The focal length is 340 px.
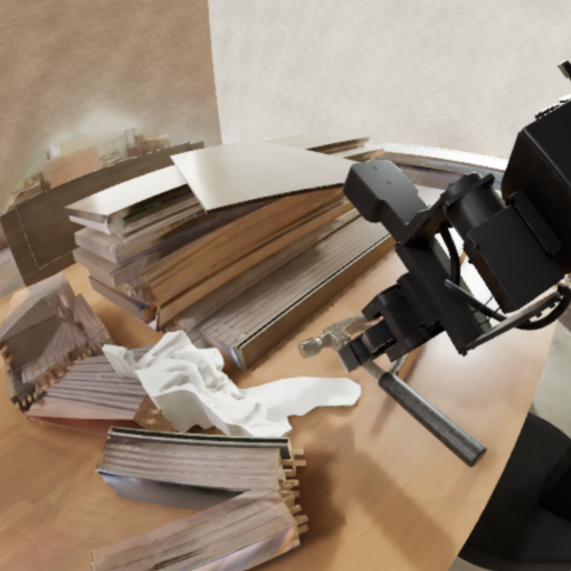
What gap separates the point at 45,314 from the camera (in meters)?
0.46

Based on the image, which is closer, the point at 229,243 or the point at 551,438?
the point at 229,243

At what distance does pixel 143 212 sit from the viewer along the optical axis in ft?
1.43

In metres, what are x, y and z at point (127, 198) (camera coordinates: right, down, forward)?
(-0.228, -0.129, 0.452)

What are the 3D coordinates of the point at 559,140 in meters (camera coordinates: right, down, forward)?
(0.131, -0.077, 0.121)

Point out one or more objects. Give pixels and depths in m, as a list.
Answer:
- white cloth [169, 365]: 0.369 m
- flat panel [241, 171]: 0.456 m

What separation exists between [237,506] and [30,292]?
0.58m

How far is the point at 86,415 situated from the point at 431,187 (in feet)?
4.42

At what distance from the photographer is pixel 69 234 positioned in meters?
0.95

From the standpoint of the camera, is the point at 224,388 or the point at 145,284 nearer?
the point at 224,388

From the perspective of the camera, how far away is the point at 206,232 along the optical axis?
0.53m

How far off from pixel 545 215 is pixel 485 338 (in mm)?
93

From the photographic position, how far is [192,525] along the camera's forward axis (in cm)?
23.2

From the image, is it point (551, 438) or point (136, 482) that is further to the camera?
point (551, 438)

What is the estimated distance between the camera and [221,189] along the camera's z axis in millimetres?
372

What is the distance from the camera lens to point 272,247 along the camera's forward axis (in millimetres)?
670

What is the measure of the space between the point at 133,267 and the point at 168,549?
0.35 metres

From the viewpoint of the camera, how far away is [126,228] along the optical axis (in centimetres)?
41.0
